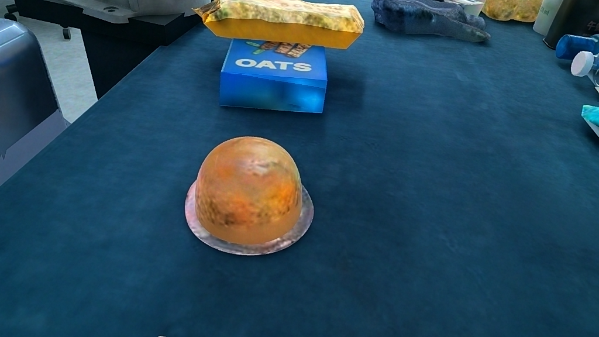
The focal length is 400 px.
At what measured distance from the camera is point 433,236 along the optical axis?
0.289m

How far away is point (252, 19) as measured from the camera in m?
0.412

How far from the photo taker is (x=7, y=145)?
1.391 feet

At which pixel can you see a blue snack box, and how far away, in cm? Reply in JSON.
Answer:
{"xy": [256, 86], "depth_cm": 37.8}

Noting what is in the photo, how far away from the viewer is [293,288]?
0.800 ft

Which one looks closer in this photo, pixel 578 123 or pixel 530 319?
pixel 530 319

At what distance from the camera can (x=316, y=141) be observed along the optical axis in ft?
1.191

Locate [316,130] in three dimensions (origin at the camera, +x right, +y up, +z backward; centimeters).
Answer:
(1.6, 3.5, -37.6)

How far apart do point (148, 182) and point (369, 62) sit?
31.8cm

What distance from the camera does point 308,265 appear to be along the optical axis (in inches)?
10.14

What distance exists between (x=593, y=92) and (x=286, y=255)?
47.1 centimetres

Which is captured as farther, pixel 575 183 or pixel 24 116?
pixel 24 116

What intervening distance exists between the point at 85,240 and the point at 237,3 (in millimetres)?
273

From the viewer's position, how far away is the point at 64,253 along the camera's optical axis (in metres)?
0.246

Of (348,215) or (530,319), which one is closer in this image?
(530,319)

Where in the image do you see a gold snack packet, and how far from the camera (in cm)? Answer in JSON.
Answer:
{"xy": [299, 15], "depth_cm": 41.6}

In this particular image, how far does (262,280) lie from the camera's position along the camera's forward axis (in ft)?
0.806

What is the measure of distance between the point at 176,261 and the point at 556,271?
25.3 cm

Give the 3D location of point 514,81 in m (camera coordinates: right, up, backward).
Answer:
(0.269, 0.109, -0.504)

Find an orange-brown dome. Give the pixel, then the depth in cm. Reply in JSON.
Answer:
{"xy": [262, 215], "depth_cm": 25.2}
